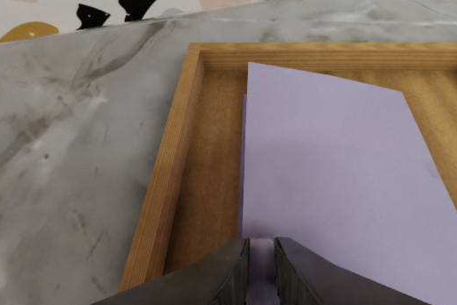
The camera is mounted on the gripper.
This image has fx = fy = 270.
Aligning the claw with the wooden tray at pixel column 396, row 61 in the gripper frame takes 8.9 cm right and 7.0 cm up.
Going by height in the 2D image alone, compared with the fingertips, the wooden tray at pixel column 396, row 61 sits higher.
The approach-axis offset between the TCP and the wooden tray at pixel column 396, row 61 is 10.7 cm.
